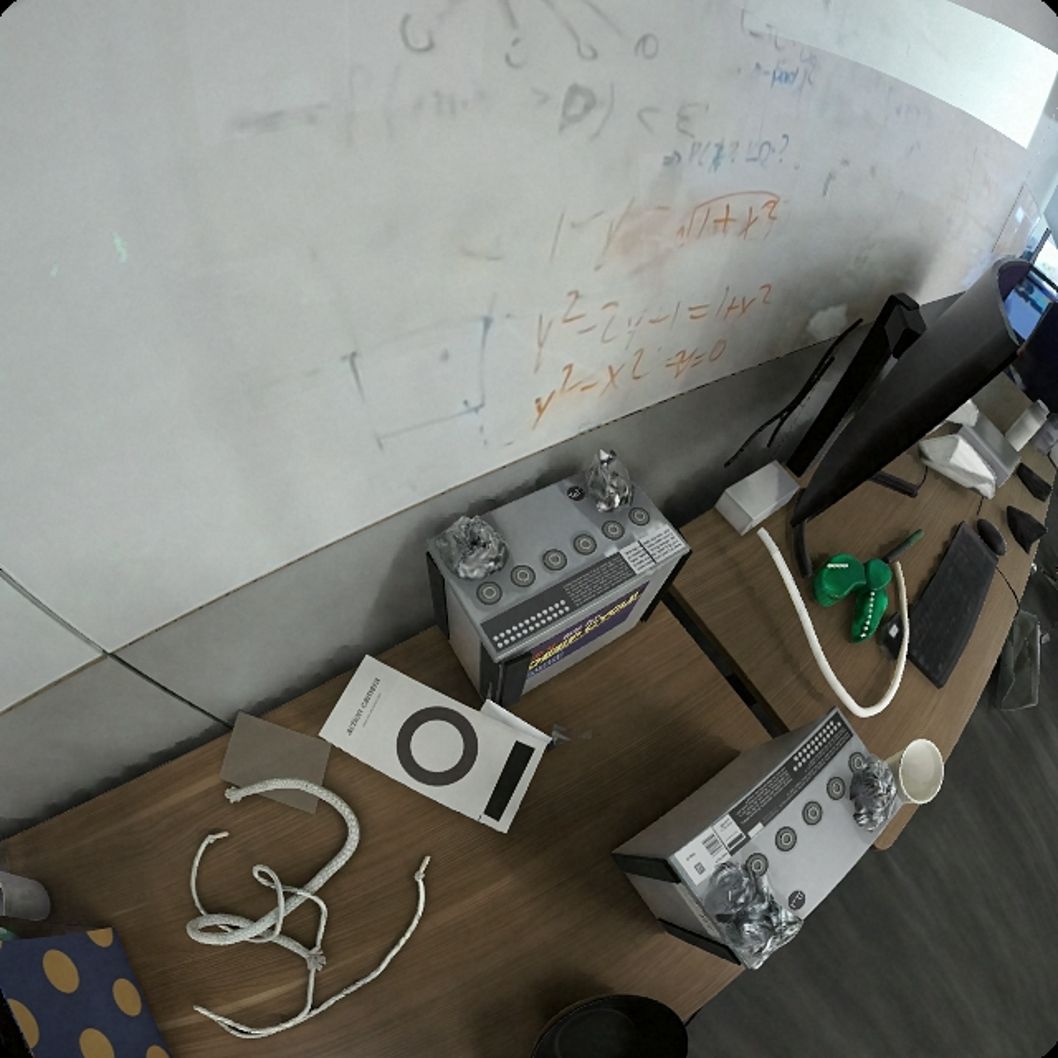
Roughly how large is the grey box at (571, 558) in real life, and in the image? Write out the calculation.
True size ≈ 28.2 cm
Endpoints: (446, 637), (655, 506)
Apparent size = √((655 - 446)² + (637 - 506)²) = 247 px
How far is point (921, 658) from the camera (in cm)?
65.1
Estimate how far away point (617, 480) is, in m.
0.508
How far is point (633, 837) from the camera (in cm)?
50.7
